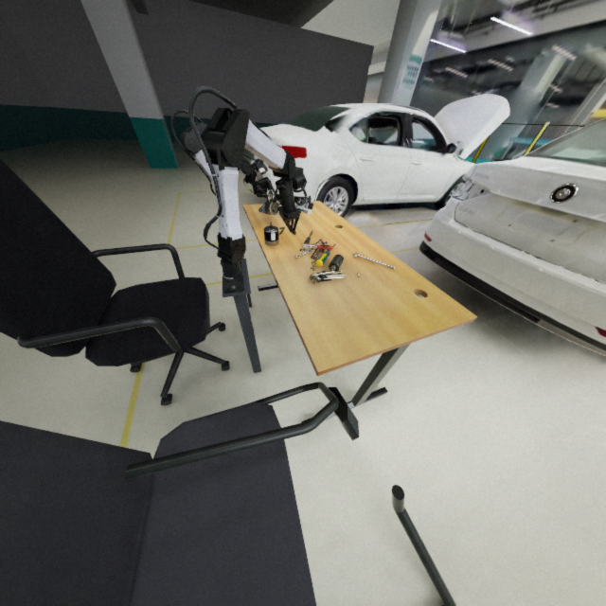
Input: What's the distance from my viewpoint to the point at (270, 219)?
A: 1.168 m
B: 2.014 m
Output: A
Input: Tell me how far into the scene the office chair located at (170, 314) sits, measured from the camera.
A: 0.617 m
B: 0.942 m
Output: B
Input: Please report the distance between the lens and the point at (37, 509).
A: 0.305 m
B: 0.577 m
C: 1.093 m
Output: A
